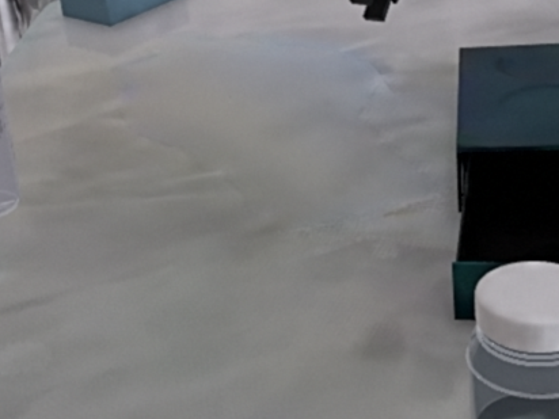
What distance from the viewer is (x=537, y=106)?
1.07 metres

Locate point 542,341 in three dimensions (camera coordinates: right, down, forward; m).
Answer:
(0.144, 0.073, 0.715)

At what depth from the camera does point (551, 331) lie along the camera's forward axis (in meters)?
0.71

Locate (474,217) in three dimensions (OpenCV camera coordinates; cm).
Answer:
(15.2, 0.6, 100.9)

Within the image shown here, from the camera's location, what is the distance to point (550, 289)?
740mm

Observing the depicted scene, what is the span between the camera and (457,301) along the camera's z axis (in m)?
0.90

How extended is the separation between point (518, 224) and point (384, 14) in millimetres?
208

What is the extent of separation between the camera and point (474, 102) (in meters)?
1.10

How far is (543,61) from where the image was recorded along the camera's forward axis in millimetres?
1170

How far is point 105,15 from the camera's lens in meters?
1.56

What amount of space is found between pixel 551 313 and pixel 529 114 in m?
0.37

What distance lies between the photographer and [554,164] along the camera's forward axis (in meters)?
1.10

